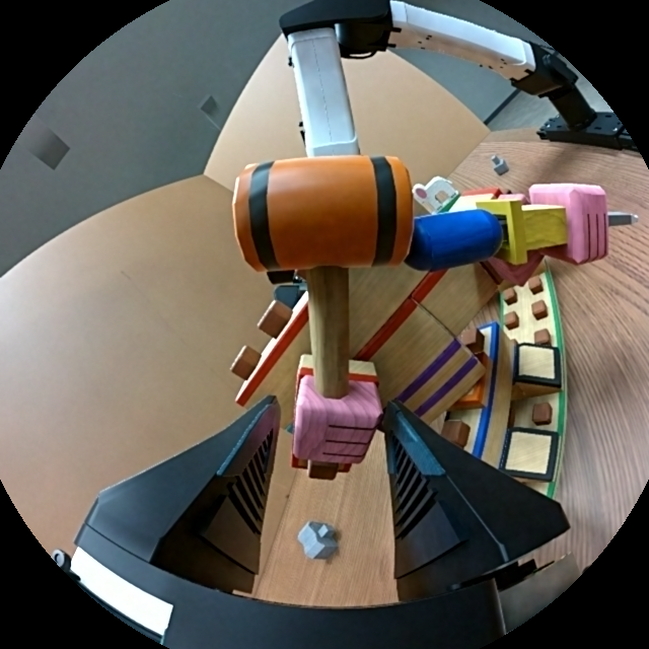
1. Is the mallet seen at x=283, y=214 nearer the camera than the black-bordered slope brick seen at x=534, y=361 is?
yes
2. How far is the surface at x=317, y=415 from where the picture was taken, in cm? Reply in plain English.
In this image, the depth of the surface at x=317, y=415 is roughly 7.3 cm.
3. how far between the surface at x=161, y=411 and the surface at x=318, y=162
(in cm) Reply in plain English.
In the real scene, the surface at x=161, y=411 and the surface at x=318, y=162 are separated by 44.6 cm, point to point.
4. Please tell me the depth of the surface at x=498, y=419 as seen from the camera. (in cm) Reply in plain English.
Along the camera's viewing axis, the surface at x=498, y=419 is 11.4 cm out.
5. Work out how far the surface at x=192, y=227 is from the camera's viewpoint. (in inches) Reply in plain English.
The camera sees the surface at x=192, y=227 at a depth of 24.8 in.
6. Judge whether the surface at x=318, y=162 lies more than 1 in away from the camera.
yes
